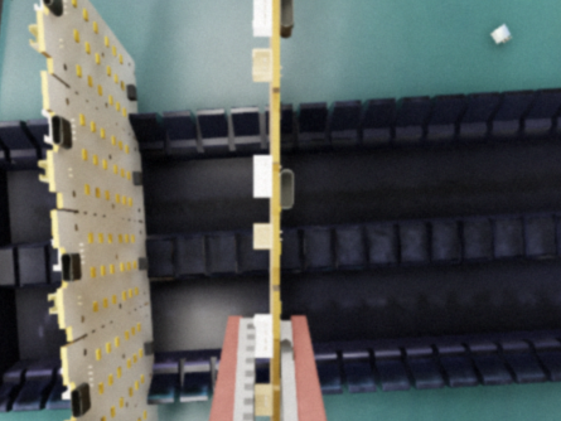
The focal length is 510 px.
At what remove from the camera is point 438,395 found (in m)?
0.270

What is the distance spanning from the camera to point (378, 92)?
280mm

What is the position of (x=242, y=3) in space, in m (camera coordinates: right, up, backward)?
(-0.021, 0.108, -0.281)

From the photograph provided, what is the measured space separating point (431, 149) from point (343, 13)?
0.086m

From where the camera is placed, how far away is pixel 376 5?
0.283 meters

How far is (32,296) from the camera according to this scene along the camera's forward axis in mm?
265

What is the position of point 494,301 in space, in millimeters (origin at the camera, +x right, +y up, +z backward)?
(113, -50, -271)

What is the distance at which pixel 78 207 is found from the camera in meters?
0.167

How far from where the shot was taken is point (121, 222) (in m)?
0.216

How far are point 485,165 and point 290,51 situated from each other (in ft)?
0.393

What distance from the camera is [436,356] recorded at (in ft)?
0.834

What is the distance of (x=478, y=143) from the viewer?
0.275 meters

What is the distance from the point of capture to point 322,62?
280 mm

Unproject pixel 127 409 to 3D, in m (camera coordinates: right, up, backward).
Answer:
(-0.063, -0.082, -0.201)
